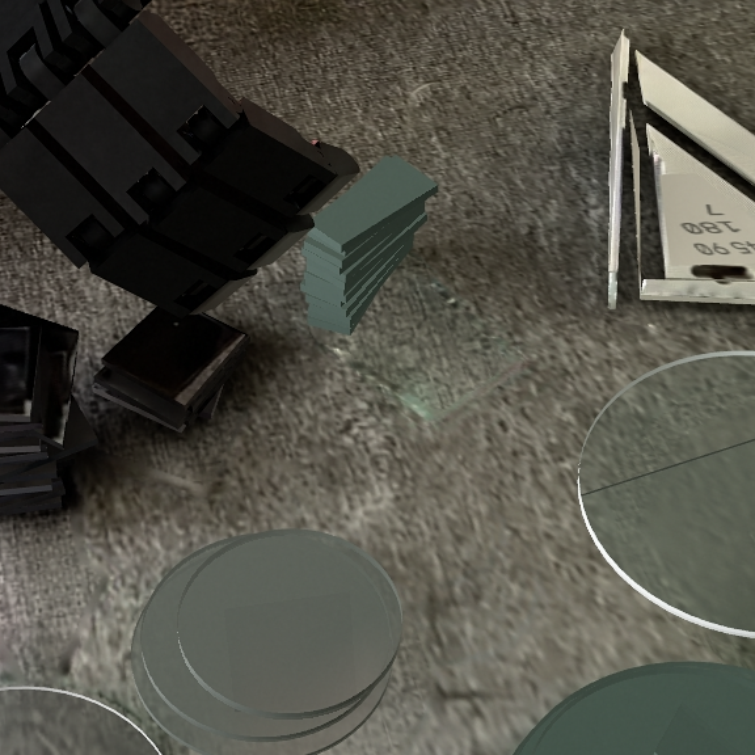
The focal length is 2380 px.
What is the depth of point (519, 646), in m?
1.057
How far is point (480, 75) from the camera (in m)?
1.309
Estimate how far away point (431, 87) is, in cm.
130.3
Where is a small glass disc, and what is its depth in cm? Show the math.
Location: (319, 623)
Opposite edges: (176, 623), (402, 623)
Apparent span = 402 − 176 = 226 px
True span ≈ 9.9 cm
Distance = focal length × true span ÷ apparent span = 2380 × 9.9 ÷ 226 = 104.3 cm
